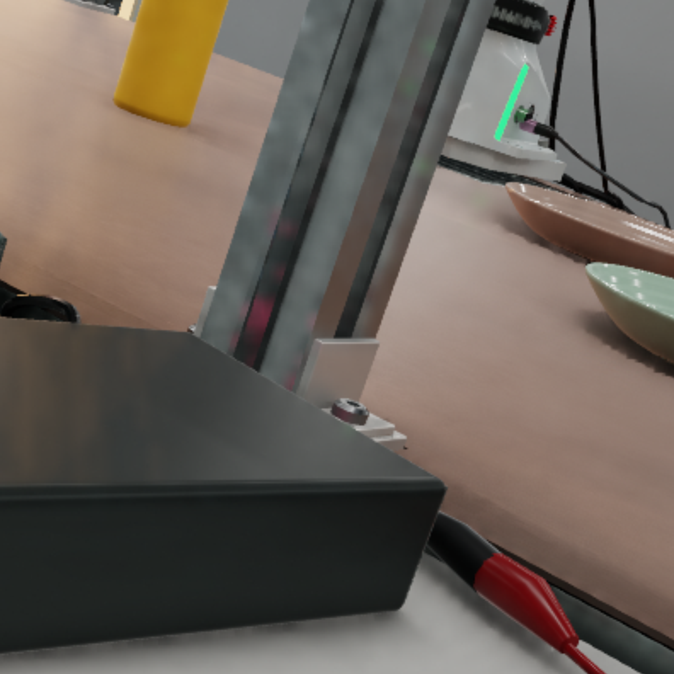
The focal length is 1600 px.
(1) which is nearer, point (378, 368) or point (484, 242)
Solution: Point (378, 368) is nearer.
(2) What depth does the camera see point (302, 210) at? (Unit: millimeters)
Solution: Point (302, 210) sits about 499 mm away.
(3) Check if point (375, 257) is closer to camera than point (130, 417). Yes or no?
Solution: no
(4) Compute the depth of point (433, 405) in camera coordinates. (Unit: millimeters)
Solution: I'd say 585 mm.
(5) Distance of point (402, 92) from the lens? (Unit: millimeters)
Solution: I'd estimate 471 mm.
